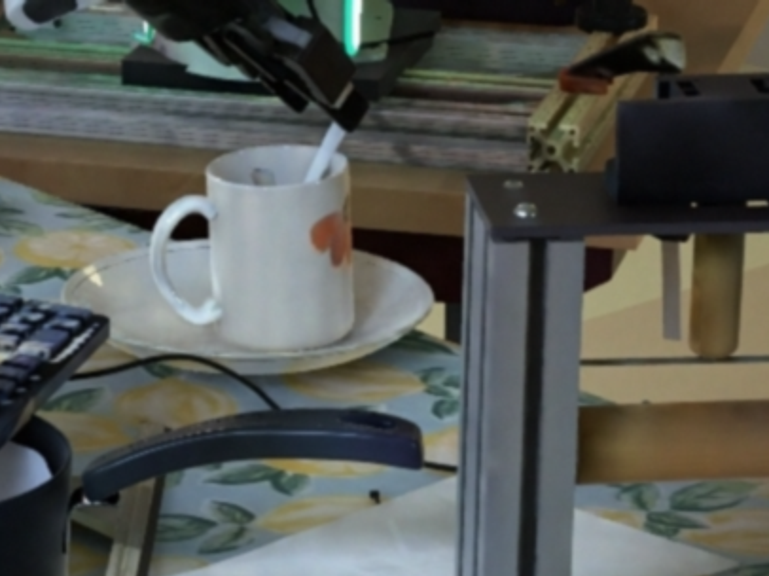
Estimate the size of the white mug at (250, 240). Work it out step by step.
True span ≈ 12.4 cm
Edges: (247, 147), (254, 350)
Apparent span = √((254 − 247)² + (350 − 147)²) = 203 px
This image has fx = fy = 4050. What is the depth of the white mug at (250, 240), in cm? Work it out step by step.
Distance = focal length × true span / apparent span = 4050 × 12.4 / 203 = 247.4 cm
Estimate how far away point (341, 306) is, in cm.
235.2
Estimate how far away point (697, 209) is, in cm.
173.3
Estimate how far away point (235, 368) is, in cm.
228.6
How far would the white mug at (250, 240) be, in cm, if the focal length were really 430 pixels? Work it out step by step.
Distance = focal length × true span / apparent span = 430 × 12.4 / 203 = 26.3 cm
